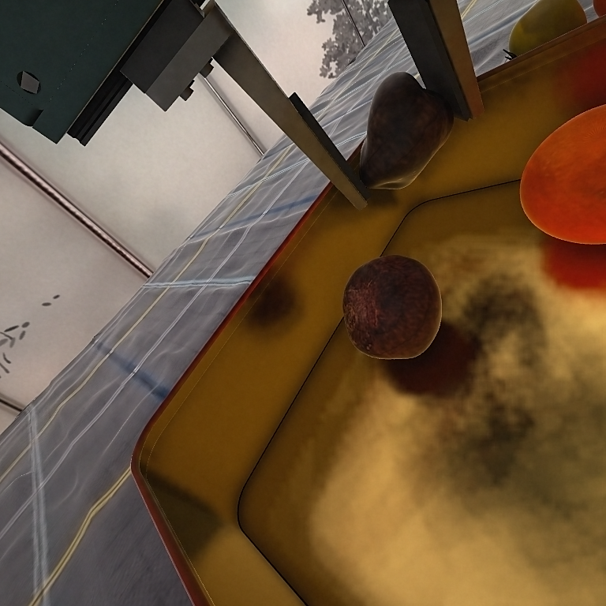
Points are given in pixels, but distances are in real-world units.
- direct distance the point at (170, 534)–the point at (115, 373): 29.8 cm
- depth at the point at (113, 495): 18.4 cm
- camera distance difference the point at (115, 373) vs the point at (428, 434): 22.4 cm
